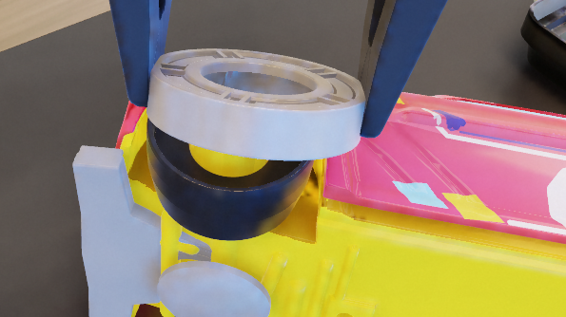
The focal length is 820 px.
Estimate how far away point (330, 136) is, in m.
0.131
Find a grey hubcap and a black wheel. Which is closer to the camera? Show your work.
Grey hubcap: at (251, 109), depth ≈ 12.6 cm
Black wheel: at (175, 176), depth ≈ 19.2 cm
Depths: 12.6 < 19.2
Closer: grey hubcap
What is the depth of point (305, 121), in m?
0.128
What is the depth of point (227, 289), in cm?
21.7
